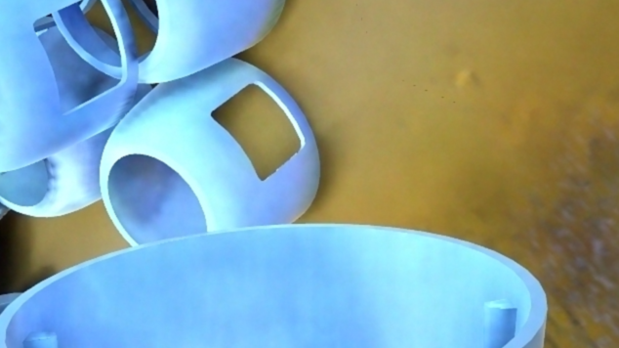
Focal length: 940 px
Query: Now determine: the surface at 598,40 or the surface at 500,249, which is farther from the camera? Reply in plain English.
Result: That would be the surface at 500,249.
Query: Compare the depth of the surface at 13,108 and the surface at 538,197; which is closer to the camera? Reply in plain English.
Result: I'd say the surface at 13,108.
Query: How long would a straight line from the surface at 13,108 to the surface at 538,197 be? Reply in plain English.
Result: It's about 15.0 centimetres.
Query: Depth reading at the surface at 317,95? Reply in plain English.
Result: The camera is 30.2 centimetres from the surface at 317,95.
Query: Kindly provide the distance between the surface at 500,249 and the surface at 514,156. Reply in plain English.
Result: Roughly 3.4 centimetres.
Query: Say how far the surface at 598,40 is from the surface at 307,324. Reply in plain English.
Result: My estimate is 13.6 centimetres.
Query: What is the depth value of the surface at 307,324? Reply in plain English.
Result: Depth: 15.0 centimetres.
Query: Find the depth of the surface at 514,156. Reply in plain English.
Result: 27.6 centimetres, roughly.
